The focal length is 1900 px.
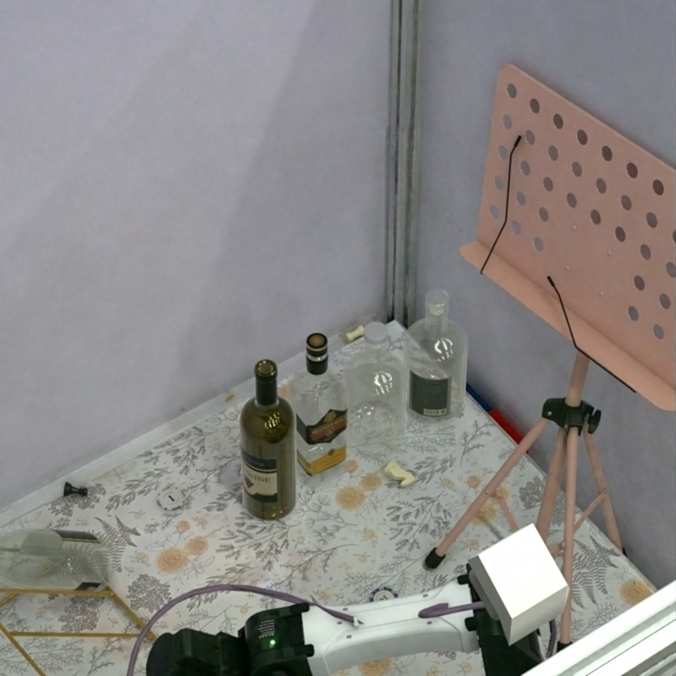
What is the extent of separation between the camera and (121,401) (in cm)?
265.4

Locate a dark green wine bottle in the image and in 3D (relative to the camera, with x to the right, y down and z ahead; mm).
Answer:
(277,476), at (-81, 186, 2538)

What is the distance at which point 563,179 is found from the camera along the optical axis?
7.427 feet

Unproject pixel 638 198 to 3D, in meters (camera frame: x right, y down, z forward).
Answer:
(0.342, -0.159, 2.162)

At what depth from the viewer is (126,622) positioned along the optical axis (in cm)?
251.2

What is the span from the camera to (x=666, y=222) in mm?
2135

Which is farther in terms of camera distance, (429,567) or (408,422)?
(408,422)

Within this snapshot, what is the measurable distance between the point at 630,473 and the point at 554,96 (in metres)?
0.562

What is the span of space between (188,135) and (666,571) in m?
0.866

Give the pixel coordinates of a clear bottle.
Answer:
(368, 399)

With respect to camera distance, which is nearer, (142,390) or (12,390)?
(12,390)

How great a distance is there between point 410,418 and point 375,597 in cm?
31.1

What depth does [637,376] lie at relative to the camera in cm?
222.6

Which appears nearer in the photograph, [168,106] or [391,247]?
[168,106]

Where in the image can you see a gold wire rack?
(114, 635)

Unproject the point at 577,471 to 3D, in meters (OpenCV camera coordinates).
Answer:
(0.335, 0.187, 2.652)

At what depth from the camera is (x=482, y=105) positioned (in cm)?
242.2

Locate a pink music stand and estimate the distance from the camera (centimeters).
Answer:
(589, 292), 228.3 centimeters

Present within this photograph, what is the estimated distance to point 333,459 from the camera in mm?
2620

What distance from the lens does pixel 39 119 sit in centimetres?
221.6

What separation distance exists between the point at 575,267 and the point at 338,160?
444mm
